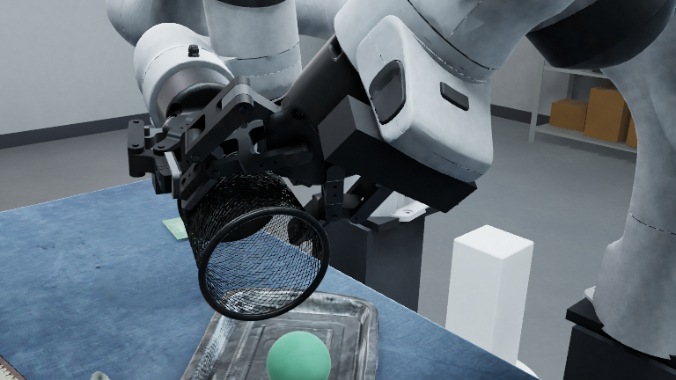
Input: Please tell me the depth of the black mesh pen cup at (248, 215) as seen from the camera. Answer in a sentence.
Output: Measured from the camera, the black mesh pen cup at (248, 215) is 384 mm away.
Input: What distance is point (361, 108) from the camera at? Tell me briefly.
Output: The camera depth at point (361, 108) is 317 mm.
Input: For this image, is the camera closer to point (657, 42) or not, when compared with point (167, 300)? (Y/N)
Output: Y
Input: Looking at this photo, what's the depth of point (227, 369)? Tell me briefly.
Output: Point (227, 369) appears at a camera distance of 661 mm.
Input: Distance of point (167, 300) relative to the black mesh pen cup at (248, 215)? Answer in a sentence.
Output: Taking depth into account, the black mesh pen cup at (248, 215) and point (167, 300) are 457 mm apart.
